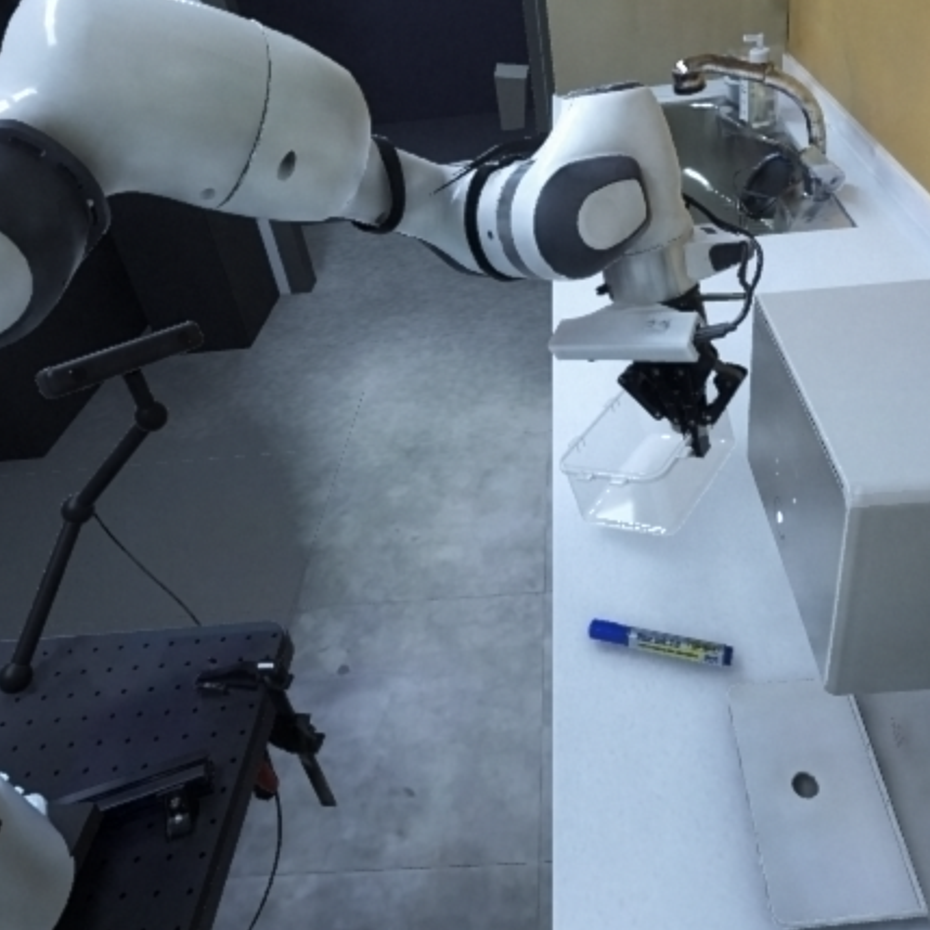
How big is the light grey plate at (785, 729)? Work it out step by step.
Real size ~ 16.7 cm
Edge pixels: (798, 680), (847, 916)
Apparent size = sqrt((847 - 798)**2 + (916 - 680)**2) = 241 px
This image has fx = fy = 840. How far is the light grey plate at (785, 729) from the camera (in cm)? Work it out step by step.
Distance from the camera = focal length * real size / apparent size = 840 * 16.7 / 241 = 58.2 cm
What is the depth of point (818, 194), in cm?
153.6
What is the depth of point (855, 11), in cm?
164.8
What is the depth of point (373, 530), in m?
2.15
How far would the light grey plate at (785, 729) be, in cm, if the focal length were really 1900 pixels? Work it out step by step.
Distance from the camera = focal length * real size / apparent size = 1900 * 16.7 / 241 = 131.7 cm
